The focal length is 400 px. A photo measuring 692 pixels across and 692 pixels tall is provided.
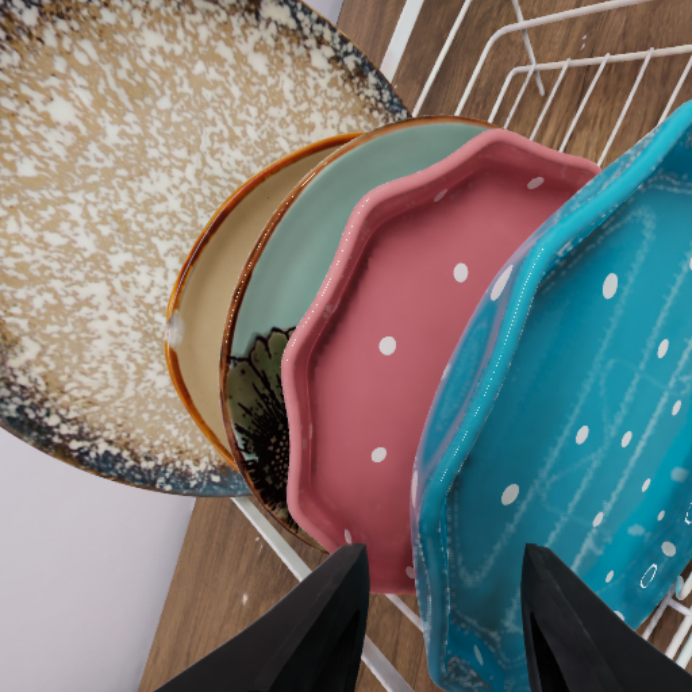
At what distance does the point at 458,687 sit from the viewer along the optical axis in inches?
3.26

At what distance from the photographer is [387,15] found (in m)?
0.584

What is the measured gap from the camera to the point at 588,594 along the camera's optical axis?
5.2cm

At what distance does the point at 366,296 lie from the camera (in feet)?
0.479

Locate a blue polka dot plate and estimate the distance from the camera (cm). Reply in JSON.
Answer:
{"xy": [598, 373], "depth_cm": 10.5}

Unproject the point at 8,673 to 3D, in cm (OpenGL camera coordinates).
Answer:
(-35.4, -37.7, -48.9)

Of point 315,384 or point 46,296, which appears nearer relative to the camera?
point 315,384

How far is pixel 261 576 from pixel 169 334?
0.341 metres

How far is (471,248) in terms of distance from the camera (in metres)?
0.157

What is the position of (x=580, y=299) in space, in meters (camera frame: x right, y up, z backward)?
(0.063, 0.011, -0.096)

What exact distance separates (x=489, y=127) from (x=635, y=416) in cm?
12.2

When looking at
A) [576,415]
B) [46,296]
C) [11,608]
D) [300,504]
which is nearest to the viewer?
[576,415]

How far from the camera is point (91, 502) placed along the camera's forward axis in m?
0.539

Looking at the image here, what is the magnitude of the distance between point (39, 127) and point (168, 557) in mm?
531

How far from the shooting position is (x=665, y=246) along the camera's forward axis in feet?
0.347

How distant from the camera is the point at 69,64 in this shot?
0.235 meters

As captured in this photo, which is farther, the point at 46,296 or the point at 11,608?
the point at 11,608

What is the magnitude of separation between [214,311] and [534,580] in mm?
168
